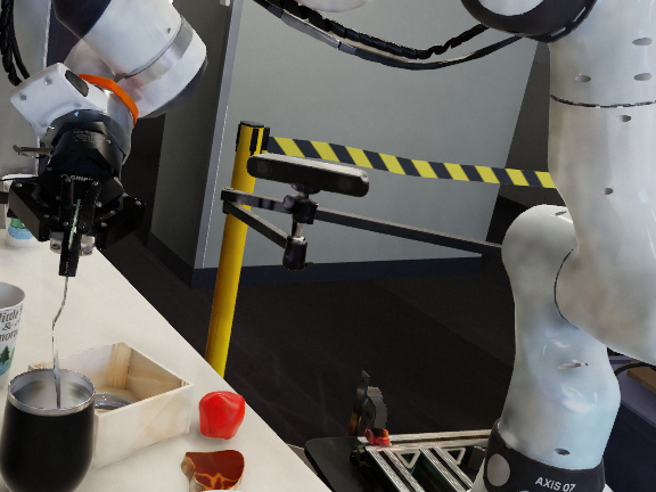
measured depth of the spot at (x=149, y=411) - 85.5 centimeters.
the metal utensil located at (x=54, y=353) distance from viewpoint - 71.2 centimeters.
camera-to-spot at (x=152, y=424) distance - 86.5 centimeters.
